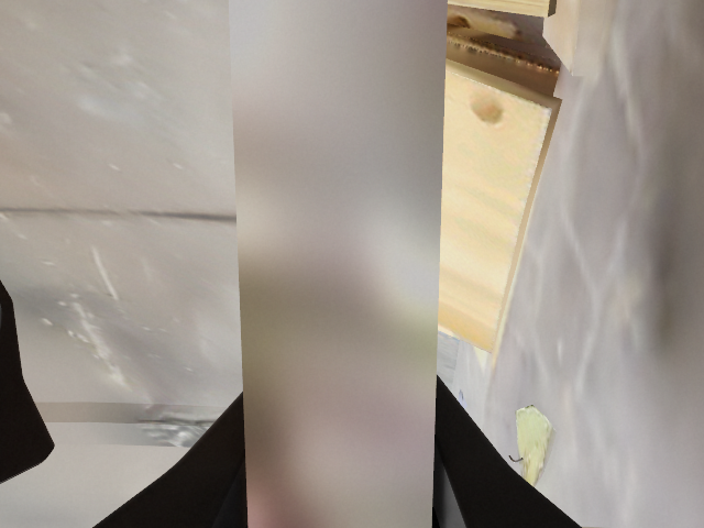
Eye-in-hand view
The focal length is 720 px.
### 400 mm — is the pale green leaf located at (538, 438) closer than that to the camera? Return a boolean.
false

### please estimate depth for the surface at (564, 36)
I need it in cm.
57.5 cm, roughly.

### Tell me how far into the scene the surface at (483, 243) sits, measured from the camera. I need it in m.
0.819 m or so.

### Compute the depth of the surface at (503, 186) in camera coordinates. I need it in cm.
Roughly 73.2 cm.

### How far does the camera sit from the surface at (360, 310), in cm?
7.6 cm, roughly.

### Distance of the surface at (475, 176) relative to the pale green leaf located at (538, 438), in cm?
~27.5 cm

